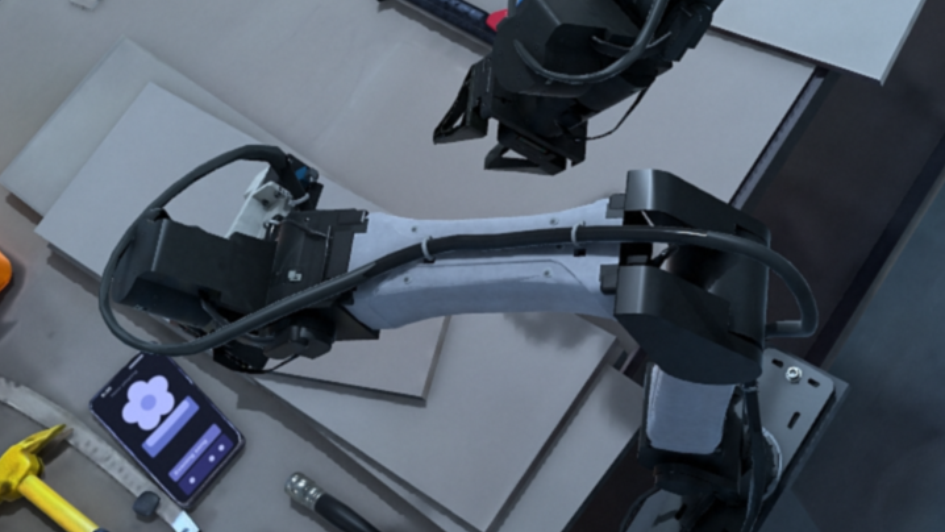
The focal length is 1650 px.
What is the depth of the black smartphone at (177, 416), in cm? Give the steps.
Actual size ~ 8.8 cm
Edge pixels: (134, 457), (203, 392)
Apparent size = sqrt((203 - 134)**2 + (457 - 392)**2) = 95 px
Distance = focal length * actual size / apparent size = 1650 * 8.8 / 95 = 152.8 cm
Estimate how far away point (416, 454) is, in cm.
142.0
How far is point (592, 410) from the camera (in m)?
1.402
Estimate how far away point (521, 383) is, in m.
1.419
